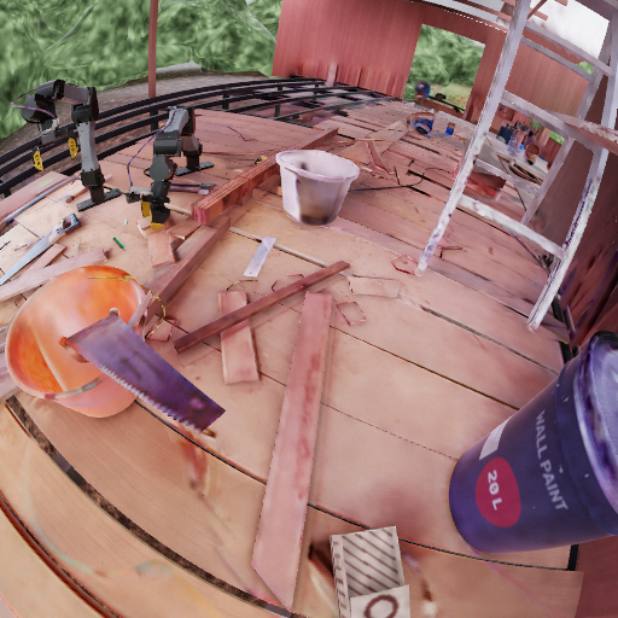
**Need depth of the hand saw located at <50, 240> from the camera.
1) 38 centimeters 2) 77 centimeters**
2)

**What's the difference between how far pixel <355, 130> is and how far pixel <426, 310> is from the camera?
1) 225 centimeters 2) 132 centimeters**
2)

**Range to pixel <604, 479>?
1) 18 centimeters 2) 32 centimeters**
1)

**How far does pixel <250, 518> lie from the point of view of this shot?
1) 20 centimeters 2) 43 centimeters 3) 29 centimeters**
2)

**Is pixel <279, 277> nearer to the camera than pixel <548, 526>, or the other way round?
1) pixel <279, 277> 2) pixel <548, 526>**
2)

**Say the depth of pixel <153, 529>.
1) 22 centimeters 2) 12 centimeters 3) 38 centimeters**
3)

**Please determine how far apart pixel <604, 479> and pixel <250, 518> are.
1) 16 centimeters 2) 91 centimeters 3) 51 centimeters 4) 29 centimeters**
3)

